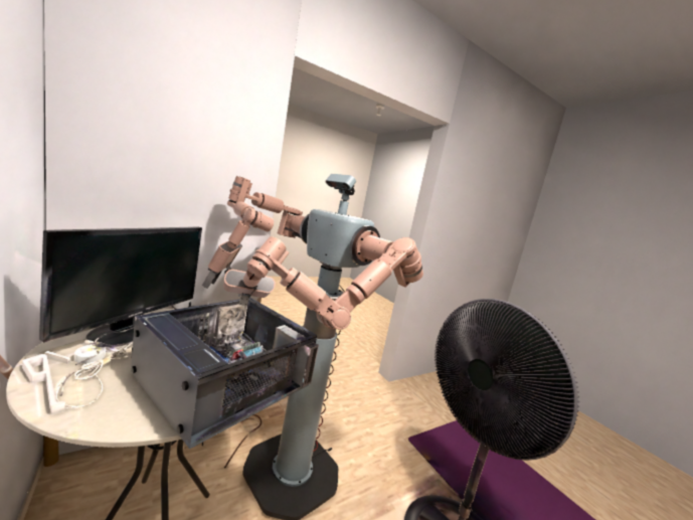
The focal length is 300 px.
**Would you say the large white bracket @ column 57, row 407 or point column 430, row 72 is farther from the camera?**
point column 430, row 72

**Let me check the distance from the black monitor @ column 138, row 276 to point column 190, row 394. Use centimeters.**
62.3 cm

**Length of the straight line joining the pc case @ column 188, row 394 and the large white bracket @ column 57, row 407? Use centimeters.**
35.0 cm

